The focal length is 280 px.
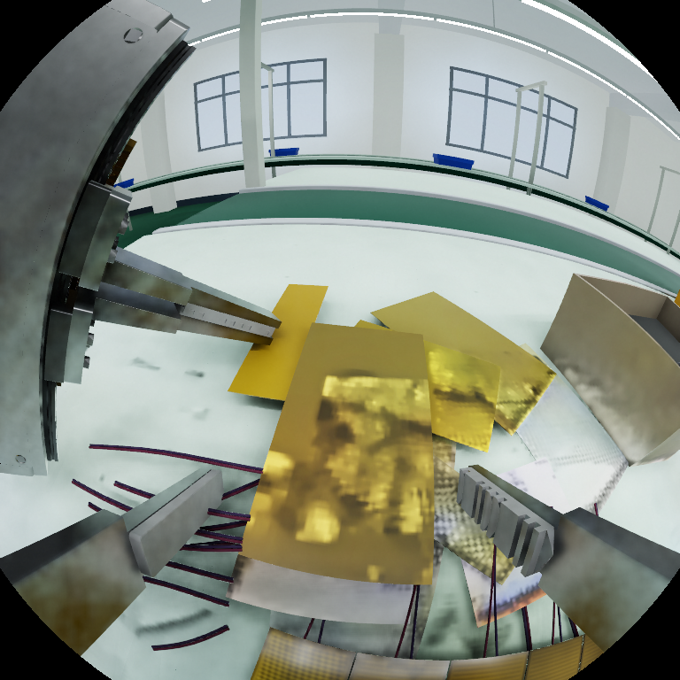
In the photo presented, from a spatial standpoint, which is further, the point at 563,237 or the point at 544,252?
the point at 563,237

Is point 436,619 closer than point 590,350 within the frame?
Yes

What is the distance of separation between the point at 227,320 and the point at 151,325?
0.030 m

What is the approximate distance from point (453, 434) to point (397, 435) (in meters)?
0.025

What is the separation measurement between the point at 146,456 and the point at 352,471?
85mm

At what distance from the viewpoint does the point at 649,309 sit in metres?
0.120

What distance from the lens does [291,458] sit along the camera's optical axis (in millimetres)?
80

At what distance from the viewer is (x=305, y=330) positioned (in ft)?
0.429

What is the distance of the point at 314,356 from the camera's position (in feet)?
0.371

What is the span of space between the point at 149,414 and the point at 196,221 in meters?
0.399

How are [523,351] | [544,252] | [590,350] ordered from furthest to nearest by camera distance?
[544,252], [523,351], [590,350]

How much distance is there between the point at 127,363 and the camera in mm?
132

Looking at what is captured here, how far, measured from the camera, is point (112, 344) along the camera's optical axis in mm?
145

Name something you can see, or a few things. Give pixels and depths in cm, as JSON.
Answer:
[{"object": "yellow strip", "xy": [323, 513], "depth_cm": 6.7}, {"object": "cardboard box", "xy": [595, 314], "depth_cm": 10.1}]

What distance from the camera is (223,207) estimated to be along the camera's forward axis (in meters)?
0.468

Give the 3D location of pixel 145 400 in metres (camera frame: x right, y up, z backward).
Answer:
(-0.095, -0.030, -0.113)

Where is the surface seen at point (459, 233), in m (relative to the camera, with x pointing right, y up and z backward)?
(0.145, 0.129, -0.303)

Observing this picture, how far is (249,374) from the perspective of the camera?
10.8 centimetres
